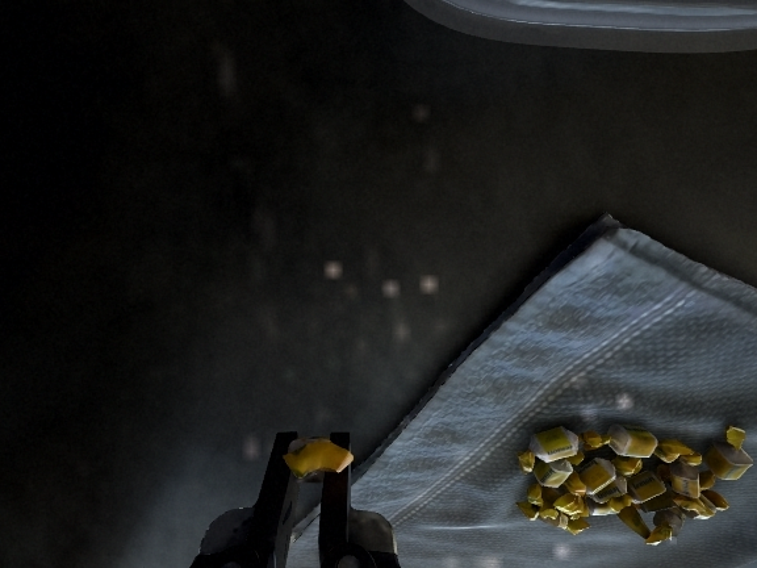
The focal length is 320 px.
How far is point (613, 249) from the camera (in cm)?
13.2
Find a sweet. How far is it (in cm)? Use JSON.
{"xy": [310, 466], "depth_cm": 8.8}
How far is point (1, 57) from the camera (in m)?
0.112
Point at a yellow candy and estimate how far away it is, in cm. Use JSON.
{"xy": [737, 462], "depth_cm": 18.2}
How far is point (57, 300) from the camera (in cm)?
16.5
